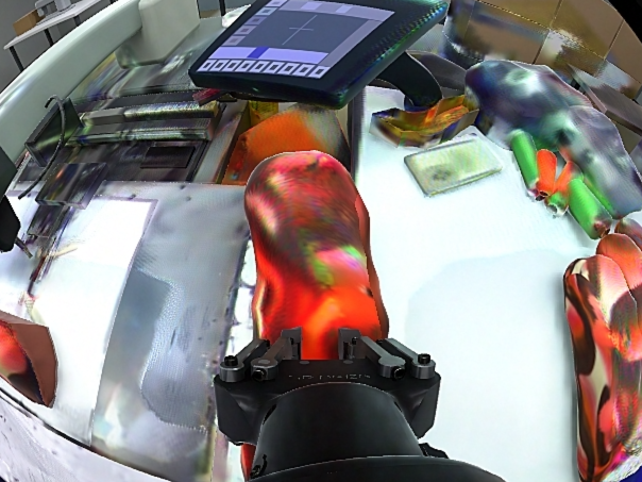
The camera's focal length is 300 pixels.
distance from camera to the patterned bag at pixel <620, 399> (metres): 0.196
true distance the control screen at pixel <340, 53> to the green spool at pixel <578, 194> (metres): 0.467
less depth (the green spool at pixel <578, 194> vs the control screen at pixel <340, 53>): control screen
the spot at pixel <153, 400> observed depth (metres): 0.299
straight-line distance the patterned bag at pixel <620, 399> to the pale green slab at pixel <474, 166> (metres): 0.426
